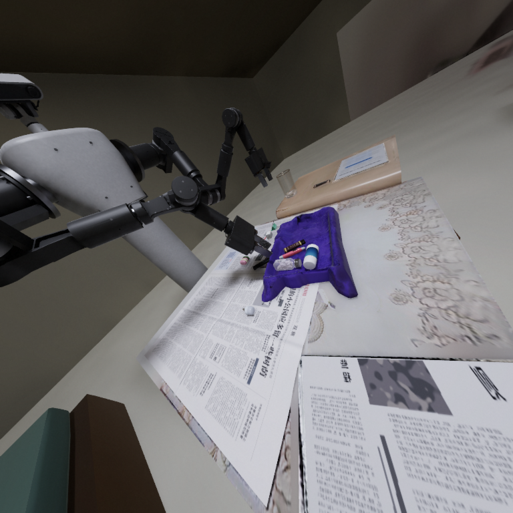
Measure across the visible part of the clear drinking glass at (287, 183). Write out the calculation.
True size: about 15.2 cm
Endpoints: (282, 172), (293, 196)
Apparent size = sqrt((293 - 282)^2 + (196 - 172)^2) = 26 px
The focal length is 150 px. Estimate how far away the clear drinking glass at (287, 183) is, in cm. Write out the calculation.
Distance = focal length * true size / apparent size = 150 * 15.2 / 26 = 87.7 cm
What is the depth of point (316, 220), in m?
0.621
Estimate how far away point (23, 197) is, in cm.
45.9
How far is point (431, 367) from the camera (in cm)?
20.4
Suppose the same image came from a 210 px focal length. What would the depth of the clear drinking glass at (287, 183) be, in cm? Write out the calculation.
Distance = focal length * true size / apparent size = 210 * 15.2 / 26 = 122.8 cm
